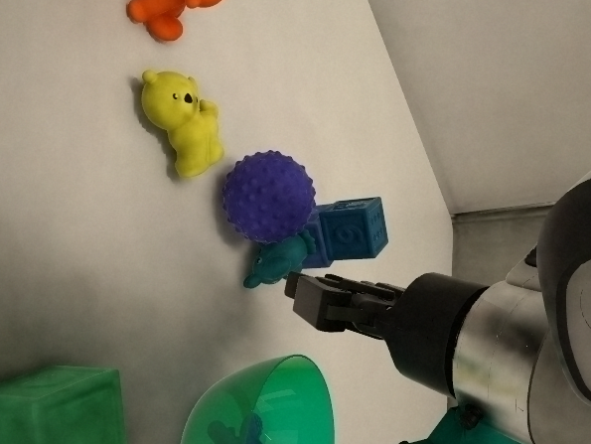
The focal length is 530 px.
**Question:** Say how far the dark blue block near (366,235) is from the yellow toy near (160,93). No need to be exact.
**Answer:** 25 centimeters

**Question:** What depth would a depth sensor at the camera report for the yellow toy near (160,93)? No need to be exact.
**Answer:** 39 centimeters

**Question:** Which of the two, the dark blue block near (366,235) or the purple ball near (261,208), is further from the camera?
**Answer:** the dark blue block

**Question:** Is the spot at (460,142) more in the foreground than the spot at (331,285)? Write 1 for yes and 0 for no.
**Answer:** 0

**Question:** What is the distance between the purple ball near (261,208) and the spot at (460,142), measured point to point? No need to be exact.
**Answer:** 89 centimeters

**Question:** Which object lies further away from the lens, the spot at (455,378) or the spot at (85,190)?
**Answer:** the spot at (85,190)

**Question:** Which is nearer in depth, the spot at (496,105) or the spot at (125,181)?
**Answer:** the spot at (125,181)

